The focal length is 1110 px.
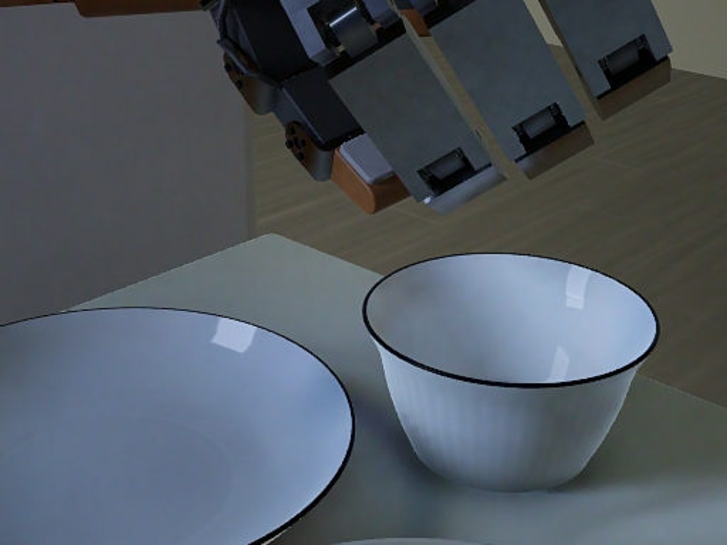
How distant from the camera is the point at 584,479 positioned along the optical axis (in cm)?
42.5

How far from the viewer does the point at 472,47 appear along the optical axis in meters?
0.368

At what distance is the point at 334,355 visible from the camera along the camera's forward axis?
1.674ft

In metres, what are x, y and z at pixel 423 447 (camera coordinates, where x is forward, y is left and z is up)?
(0.420, -0.023, -0.066)

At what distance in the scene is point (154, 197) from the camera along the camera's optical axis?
64.38 inches

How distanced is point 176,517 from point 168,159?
128.8 centimetres

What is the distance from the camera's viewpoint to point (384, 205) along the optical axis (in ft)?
1.541

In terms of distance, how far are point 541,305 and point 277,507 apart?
15.2 cm

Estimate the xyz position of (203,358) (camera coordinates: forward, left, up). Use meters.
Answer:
(0.466, 0.067, -0.036)

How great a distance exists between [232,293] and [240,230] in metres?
1.232

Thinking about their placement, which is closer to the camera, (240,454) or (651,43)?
(651,43)

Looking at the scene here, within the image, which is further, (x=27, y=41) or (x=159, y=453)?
(x=27, y=41)

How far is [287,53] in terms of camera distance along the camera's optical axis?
19.58 inches

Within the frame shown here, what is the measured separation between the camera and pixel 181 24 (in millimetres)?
1578

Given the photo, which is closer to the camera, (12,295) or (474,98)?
(474,98)

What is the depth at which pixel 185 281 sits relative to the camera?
1.902 ft

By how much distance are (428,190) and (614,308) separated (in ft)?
0.324
